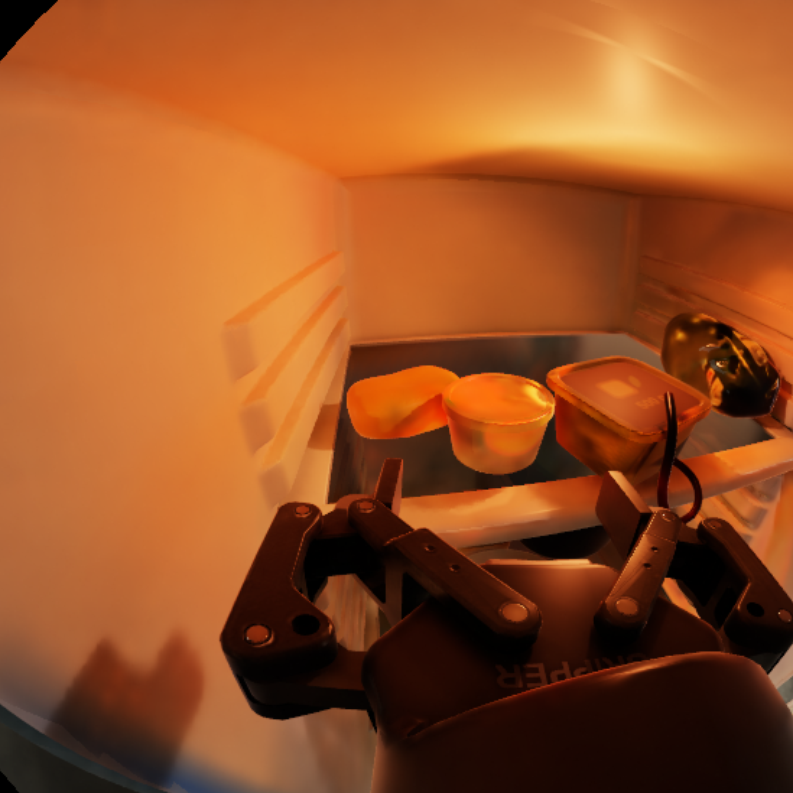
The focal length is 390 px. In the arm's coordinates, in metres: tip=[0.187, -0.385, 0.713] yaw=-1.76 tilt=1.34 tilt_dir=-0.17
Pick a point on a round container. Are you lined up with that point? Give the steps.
Round container: pixel (494, 441)
Going straight down, the gripper lands at: (454, 757)
Error right in the image: about 0.006 m
Error up in the image: about 0.074 m
Image right, in the arm's axes = (cos(yaw), sin(yaw)) = (cos(-1.76), sin(-1.76)) = (-0.188, -0.982)
Image up, in the arm's axes = (-sin(yaw), cos(yaw)) = (0.982, -0.188)
Move = error right * image right + error up * image up = 0.006 * (-0.188, -0.982) + 0.074 * (0.982, -0.188) = (0.072, -0.020) m
Goal = tip + move = (0.187, -0.385) + (0.072, -0.020) = (0.259, -0.405) m
Distance to move = sqrt(0.072^2 + (-0.020)^2) = 0.075 m
Lined up (within 0.02 m)? 0.075 >= 0.02, so no
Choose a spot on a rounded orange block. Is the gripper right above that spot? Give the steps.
Rounded orange block: pixel (379, 402)
Going straight down, the gripper lands at: (454, 757)
Error right in the image: about -0.077 m
Error up in the image: about 0.122 m
Image right, in the arm's axes = (cos(yaw), sin(yaw)) = (cos(-1.76), sin(-1.76)) = (-0.188, -0.982)
Image up, in the arm's axes = (-sin(yaw), cos(yaw)) = (0.982, -0.188)
Move = error right * image right + error up * image up = -0.077 * (-0.188, -0.982) + 0.122 * (0.982, -0.188) = (0.134, 0.053) m
Goal = tip + move = (0.187, -0.385) + (0.134, 0.053) = (0.321, -0.332) m
Distance to move = sqrt(0.134^2 + 0.053^2) = 0.144 m
Lined up (within 0.02 m)? 0.144 >= 0.02, so no
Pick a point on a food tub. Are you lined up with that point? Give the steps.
Food tub: pixel (642, 412)
Going straight down, the gripper lands at: (454, 757)
Error right in the image: about 0.105 m
Error up in the image: about 0.072 m
Image right, in the arm's axes = (cos(yaw), sin(yaw)) = (cos(-1.76), sin(-1.76)) = (-0.188, -0.982)
Image up, in the arm's axes = (-sin(yaw), cos(yaw)) = (0.982, -0.188)
Move = error right * image right + error up * image up = 0.105 * (-0.188, -0.982) + 0.072 * (0.982, -0.188) = (0.051, -0.117) m
Goal = tip + move = (0.187, -0.385) + (0.051, -0.117) = (0.238, -0.502) m
Distance to move = sqrt(0.051^2 + (-0.117)^2) = 0.128 m
Lined up (within 0.02 m)? 0.128 >= 0.02, so no
